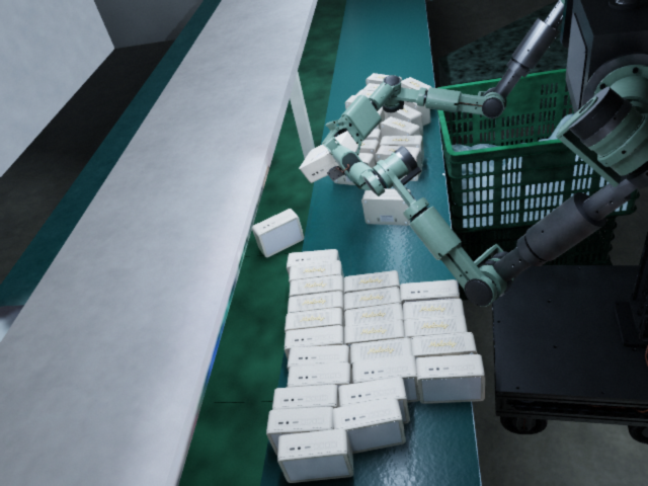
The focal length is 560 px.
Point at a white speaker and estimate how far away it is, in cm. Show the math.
Pixel: (284, 223)
Opposite edges: (257, 242), (299, 222)
Apparent span = sqrt((299 - 257)^2 + (242 - 222)^2) = 47 px
Real span ≈ 14.6 cm
Distance from the camera = focal length * real span / apparent span = 560 * 14.6 / 47 = 174.0 cm
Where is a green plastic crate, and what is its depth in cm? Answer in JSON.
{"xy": [549, 166], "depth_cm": 183.6}
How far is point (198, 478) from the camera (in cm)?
125.0
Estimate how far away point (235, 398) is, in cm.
139.2
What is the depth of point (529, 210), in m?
1.958
